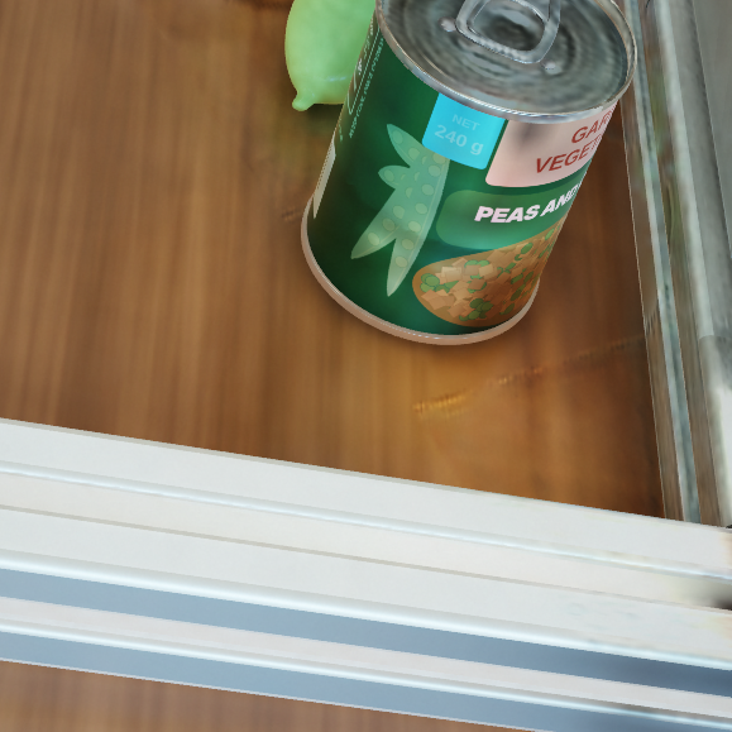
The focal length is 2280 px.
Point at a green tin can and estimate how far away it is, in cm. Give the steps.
Pixel: (493, 202)
Edges: (344, 101), (581, 180)
Span in the image = sqrt((581 - 344)**2 + (180 - 101)**2) = 250 px
Actual span ~ 6.3 cm
Distance from the camera = focal length * actual span / span in the image = 2280 * 6.3 / 250 = 57.5 cm
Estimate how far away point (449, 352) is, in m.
0.602
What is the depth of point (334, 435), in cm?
57.3
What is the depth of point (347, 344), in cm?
59.5
